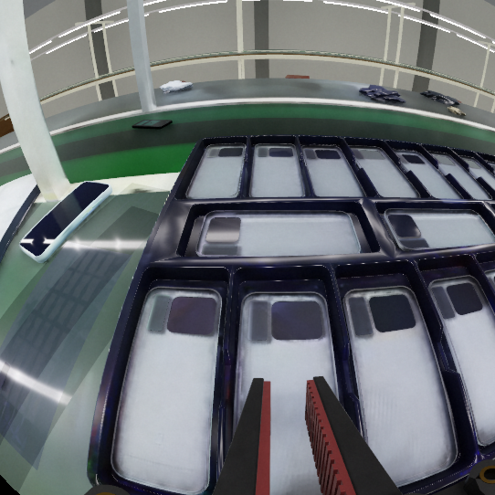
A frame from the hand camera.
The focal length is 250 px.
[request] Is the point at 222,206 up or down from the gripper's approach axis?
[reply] To aim directly at the point at 222,206, the end effector must shift, in its own frame, up.
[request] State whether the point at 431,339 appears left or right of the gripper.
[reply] To center on the point at 431,339, the arm must translate right.
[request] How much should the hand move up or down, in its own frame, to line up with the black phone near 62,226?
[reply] In the end effector's frame, the vertical correction needed to align with the black phone near 62,226 is 9.8 centimetres up.
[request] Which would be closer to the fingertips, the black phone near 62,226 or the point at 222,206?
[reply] Of the two candidates, the black phone near 62,226 and the point at 222,206, the one nearest the TCP is the point at 222,206.
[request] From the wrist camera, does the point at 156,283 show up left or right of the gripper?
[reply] To reach the point at 156,283, the hand has to go left.
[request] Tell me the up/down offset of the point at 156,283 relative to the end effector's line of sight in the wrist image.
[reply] Looking through the wrist camera, the vertical separation between the gripper's forward line and the point at 156,283 is 4.5 centimetres up.
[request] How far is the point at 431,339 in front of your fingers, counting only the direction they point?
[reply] Moving straight along its axis, the tool tip reaches the level of the point at 431,339 after 4.2 centimetres.
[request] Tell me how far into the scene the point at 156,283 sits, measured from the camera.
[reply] The range from the camera to the point at 156,283 is 17.2 centimetres.
